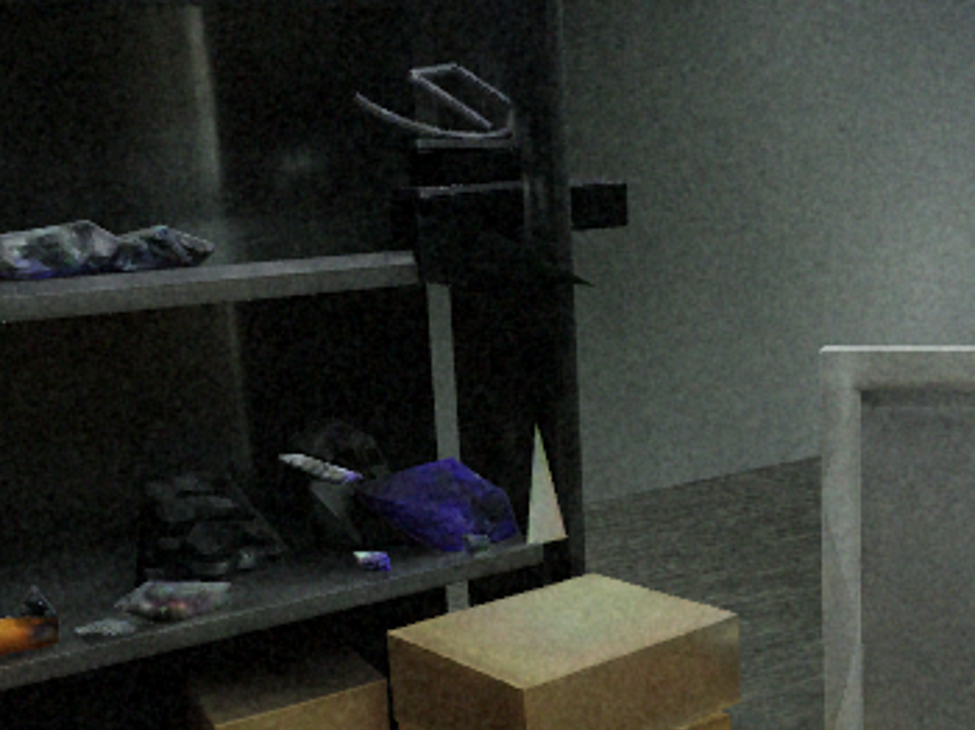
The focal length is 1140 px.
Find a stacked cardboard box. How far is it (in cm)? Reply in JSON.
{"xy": [494, 678], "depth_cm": 116.7}
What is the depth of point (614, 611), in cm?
132.0
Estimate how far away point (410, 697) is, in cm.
129.6
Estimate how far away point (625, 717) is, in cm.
121.1
